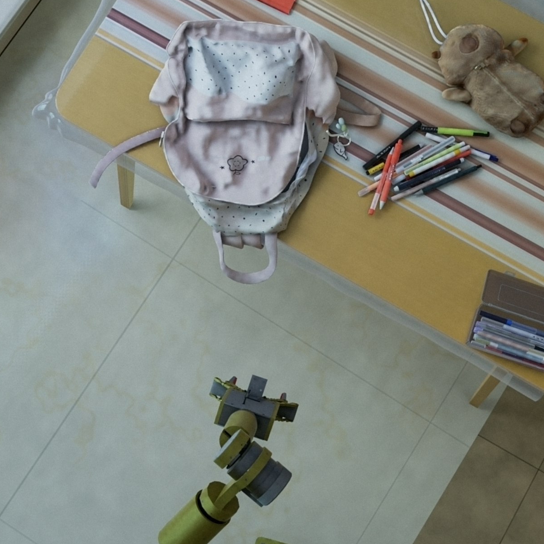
Under 3 m from the camera, the black marker at column 389, row 146? True or false?
Answer: True.
Could you figure out which of the surface at column 240, row 518 and the pale pink backpack at column 238, row 119 is farther away?
Answer: The surface at column 240, row 518.
Let me know the depth of the dark teal pen at column 448, row 180. (Unit: m)
Answer: 2.13 m.
Checking: how far is the brown plush animal at column 486, row 73 from my camera right now? (Unit: m)
Answer: 2.12 m.
What is the depth value of the surface at column 380, row 44? (Unit: m)
Answer: 2.20 m.
Where along the depth axis is the surface at column 485, row 163, counting from the camera? (Unit: m)
Answer: 2.15 m.
Farther one, the surface at column 121, row 289 or the surface at column 305, row 140?
Answer: The surface at column 121, row 289.
